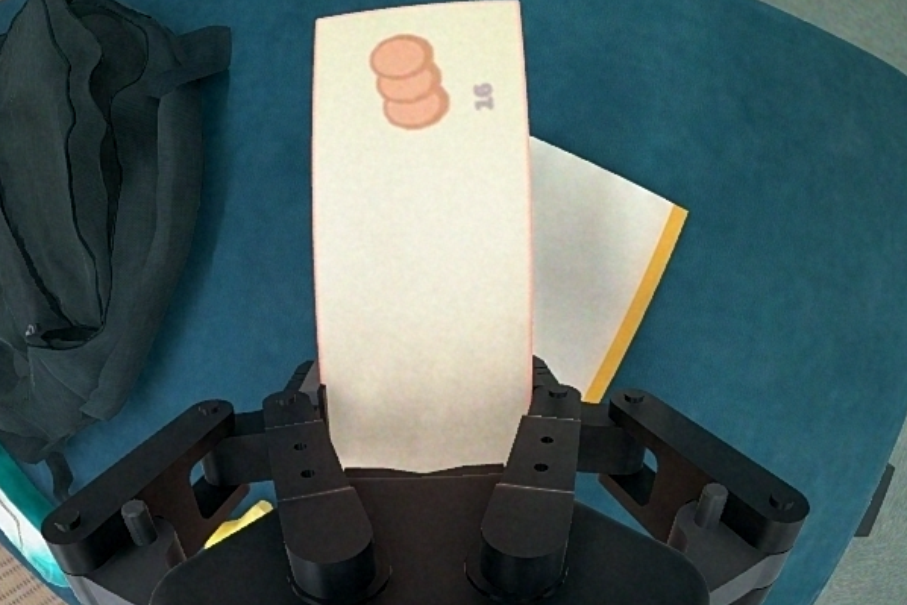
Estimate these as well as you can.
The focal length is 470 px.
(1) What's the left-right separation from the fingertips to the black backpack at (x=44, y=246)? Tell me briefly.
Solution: Should be 26.3 centimetres left.
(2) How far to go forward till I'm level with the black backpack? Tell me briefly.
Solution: 11.9 centimetres more.
